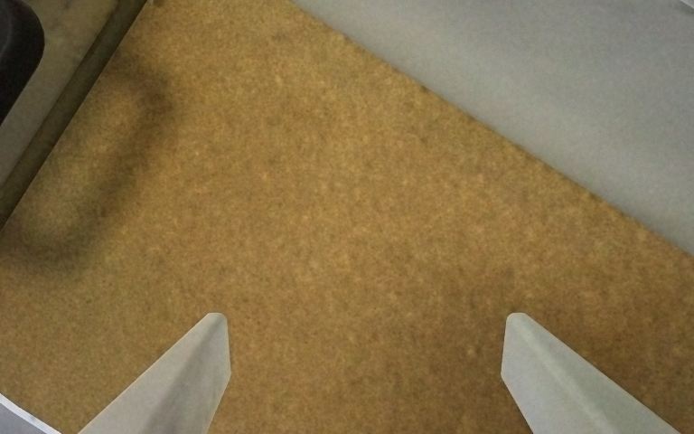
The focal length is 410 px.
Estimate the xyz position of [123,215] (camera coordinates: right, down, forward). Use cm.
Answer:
(-22.5, -0.1, 41.0)

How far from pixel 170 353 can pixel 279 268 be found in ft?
1.054

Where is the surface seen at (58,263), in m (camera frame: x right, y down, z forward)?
(-0.293, 0.047, 0.415)

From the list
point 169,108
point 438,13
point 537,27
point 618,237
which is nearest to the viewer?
point 537,27

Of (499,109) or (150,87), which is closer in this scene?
(499,109)

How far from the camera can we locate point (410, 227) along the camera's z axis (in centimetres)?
39.0

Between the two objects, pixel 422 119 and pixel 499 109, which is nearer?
pixel 499 109

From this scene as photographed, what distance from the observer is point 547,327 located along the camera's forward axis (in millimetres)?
380

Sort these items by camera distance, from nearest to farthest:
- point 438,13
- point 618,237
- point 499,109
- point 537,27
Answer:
1. point 537,27
2. point 438,13
3. point 499,109
4. point 618,237

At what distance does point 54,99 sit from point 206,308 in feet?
0.842

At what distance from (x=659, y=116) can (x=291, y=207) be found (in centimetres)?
28.8

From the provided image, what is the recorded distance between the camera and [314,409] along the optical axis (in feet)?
1.294

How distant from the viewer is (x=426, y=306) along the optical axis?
1.273 feet

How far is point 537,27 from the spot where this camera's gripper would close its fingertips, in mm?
202

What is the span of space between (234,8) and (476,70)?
0.251m

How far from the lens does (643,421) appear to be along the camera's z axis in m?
0.061

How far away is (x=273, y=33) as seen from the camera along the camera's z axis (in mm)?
401

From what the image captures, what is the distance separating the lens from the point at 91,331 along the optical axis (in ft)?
1.350

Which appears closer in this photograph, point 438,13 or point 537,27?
point 537,27

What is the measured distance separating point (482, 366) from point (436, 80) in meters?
0.266

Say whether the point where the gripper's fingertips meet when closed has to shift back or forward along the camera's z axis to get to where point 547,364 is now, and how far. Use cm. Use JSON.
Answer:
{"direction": "back", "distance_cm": 2.3}

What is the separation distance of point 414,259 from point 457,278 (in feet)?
0.144

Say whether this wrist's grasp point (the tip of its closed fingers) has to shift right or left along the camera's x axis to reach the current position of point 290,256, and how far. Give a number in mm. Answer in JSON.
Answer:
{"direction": "left", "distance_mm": 60}

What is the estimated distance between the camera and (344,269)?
0.394m

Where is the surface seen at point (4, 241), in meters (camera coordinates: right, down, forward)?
(-0.352, 0.025, 0.419)

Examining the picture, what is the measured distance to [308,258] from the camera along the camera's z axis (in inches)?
15.61

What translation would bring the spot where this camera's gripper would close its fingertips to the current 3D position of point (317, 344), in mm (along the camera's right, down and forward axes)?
(-33, 91, 295)
